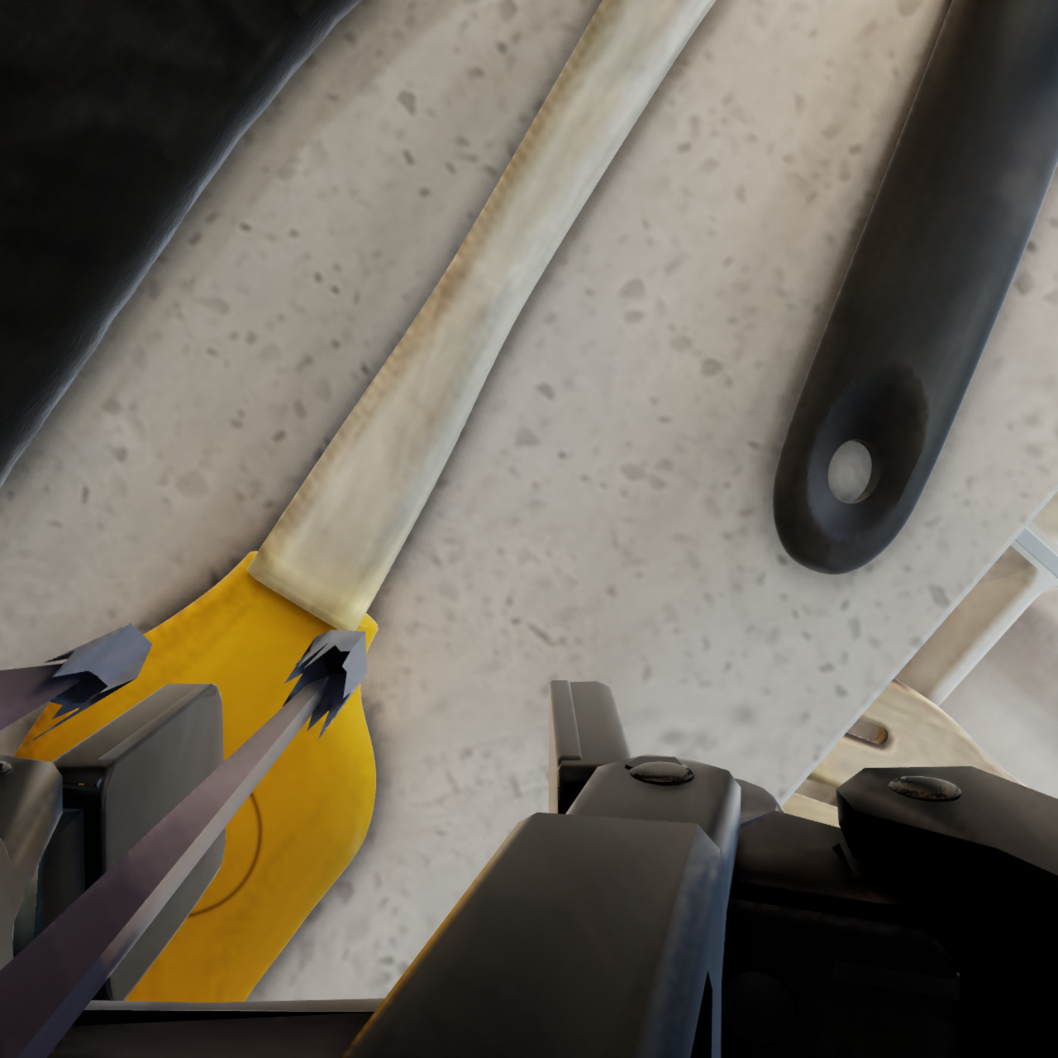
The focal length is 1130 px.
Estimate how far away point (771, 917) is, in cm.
7.8
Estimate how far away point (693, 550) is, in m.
0.221
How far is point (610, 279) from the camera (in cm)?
21.6
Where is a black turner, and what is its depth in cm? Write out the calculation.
Location: (914, 378)
Endpoints: (854, 253), (999, 310)
Size in the image = sqrt((999 - 854)^2 + (310 - 253)^2) = 156 px
Real size ≈ 2.7 cm
Distance from the camera = focal length * real size / size in the image = 1130 * 2.7 / 156 = 19.6 cm
